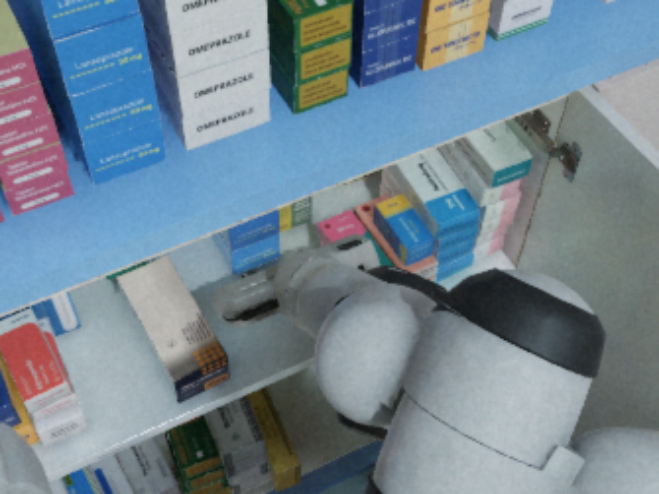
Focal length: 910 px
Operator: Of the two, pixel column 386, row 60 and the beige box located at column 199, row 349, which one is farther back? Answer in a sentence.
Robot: The beige box located at column 199, row 349 is the more distant one.
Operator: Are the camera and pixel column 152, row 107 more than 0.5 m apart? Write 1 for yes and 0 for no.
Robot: 1
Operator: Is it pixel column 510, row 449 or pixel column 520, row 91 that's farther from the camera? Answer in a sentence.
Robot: It would be pixel column 520, row 91.
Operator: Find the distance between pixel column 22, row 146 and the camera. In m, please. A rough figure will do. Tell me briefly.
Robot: Close to 0.79 m.
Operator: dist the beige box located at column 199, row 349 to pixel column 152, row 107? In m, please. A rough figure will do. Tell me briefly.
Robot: Close to 0.43 m.
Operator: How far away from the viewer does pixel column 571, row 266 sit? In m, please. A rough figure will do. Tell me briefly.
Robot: Approximately 1.20 m.
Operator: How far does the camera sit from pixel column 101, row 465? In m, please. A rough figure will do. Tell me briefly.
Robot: Maybe 1.39 m.
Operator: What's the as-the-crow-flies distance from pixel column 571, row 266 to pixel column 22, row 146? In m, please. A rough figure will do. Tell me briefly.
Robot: Close to 0.72 m.
